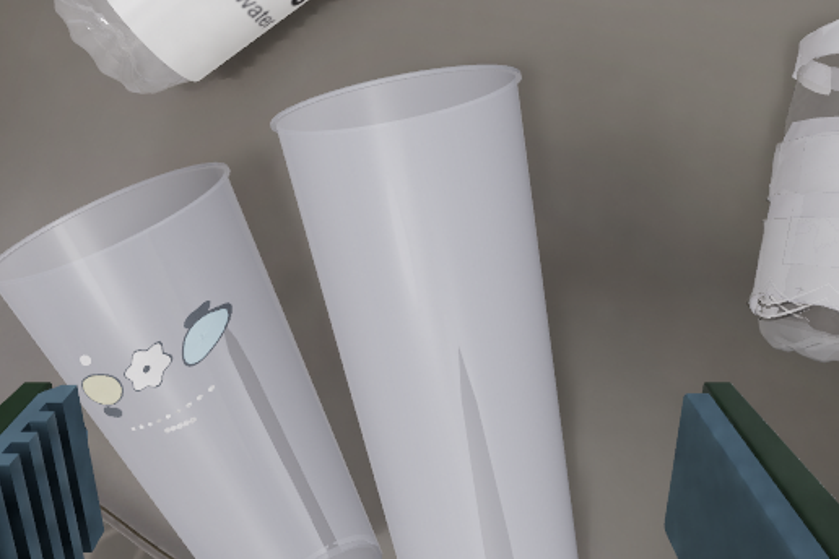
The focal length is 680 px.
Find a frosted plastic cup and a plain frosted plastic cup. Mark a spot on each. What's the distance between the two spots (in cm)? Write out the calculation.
Frosted plastic cup: at (210, 402), depth ≈ 20.2 cm
Plain frosted plastic cup: at (499, 550), depth ≈ 19.2 cm
Offset in the image plane ≈ 9.3 cm
Depth offset = 20.2 - 19.2 = 1.0 cm
Distance = √(offset in the image plane² + depth offset²) = √(9.3² + 1.0²) = 9.4 cm
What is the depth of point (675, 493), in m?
0.09
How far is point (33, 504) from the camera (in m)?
0.08
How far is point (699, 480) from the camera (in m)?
0.08
